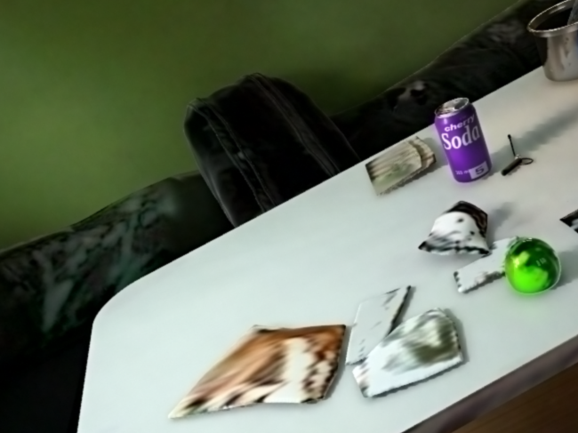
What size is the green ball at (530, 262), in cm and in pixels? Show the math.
Actual size: about 6.5 cm
Endpoints: (526, 238), (537, 293)
Apparent size = sqrt((537 - 526)^2 + (293 - 238)^2) = 56 px
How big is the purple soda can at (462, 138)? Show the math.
Actual size: about 13.3 cm
Endpoints: (450, 101), (476, 181)
Apparent size = sqrt((476 - 450)^2 + (181 - 101)^2) = 84 px
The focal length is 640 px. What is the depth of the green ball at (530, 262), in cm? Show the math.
Depth = focal length * actual size / apparent size = 640 * 6.5 / 56 = 74.3 cm
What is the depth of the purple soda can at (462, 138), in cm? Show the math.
Depth = focal length * actual size / apparent size = 640 * 13.3 / 84 = 101.3 cm
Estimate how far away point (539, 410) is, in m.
1.592
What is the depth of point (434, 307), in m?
0.817
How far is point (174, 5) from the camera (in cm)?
164.0
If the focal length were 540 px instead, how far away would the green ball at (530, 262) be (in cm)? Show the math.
Depth = focal length * actual size / apparent size = 540 * 6.5 / 56 = 62.7 cm
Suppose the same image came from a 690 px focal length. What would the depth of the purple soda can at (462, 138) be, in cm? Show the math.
Depth = focal length * actual size / apparent size = 690 * 13.3 / 84 = 109.2 cm
